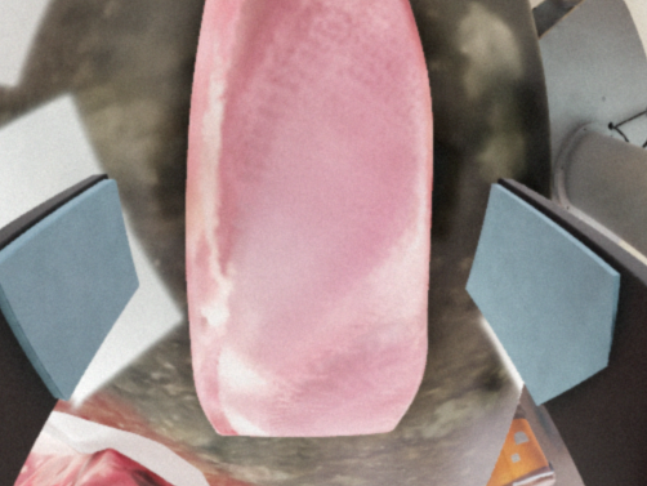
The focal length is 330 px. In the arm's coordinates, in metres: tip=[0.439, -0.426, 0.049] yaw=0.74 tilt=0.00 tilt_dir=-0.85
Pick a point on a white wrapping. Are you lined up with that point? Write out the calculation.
White wrapping: pixel (164, 459)
Where the gripper would land: (302, 228)
Gap right in the image ≈ -0.079 m
Gap up in the image ≈ -0.152 m
Image right, in the arm's axes = (cos(yaw), sin(yaw)) = (cos(0.74), sin(0.74)) = (0.738, 0.674)
Image up, in the arm's axes = (-sin(yaw), cos(yaw)) = (-0.674, 0.738)
Move = gap right * image right + gap up * image up = -0.079 * (0.738, 0.674) + (-0.152) * (-0.674, 0.738) = (0.044, -0.165) m
New position = tip + move = (0.439, -0.426) + (0.044, -0.165) = (0.483, -0.591) m
Length of the move = sqrt(0.044^2 + (-0.165)^2) = 0.171 m
Lined up (within 0.02 m)? 0.171 >= 0.02, so no
